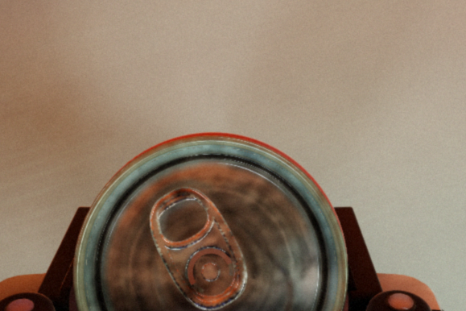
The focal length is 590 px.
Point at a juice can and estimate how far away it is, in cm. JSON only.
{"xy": [168, 294], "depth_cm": 11.4}
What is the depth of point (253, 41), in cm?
25.0
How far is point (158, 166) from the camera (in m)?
0.118
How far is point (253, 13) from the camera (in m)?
0.252
